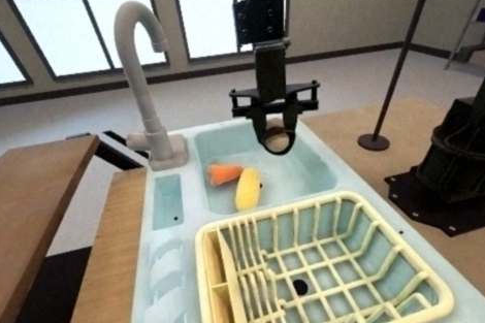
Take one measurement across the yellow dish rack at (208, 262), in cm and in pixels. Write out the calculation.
Physical size ≈ 18.2 cm
Opposite edges: (201, 314), (408, 245)
Size in pixels = √((408 - 201)² + (314 - 245)²) = 218 px
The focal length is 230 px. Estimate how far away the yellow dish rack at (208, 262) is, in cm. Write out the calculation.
Depth = focal length · physical size / size in pixels = 230 · 18.2 / 218 = 19.2 cm
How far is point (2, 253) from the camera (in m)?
0.236
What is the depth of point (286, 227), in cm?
26.5
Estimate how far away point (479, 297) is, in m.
0.172
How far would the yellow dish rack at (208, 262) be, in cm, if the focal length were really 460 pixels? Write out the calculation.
Depth = focal length · physical size / size in pixels = 460 · 18.2 / 218 = 38.4 cm
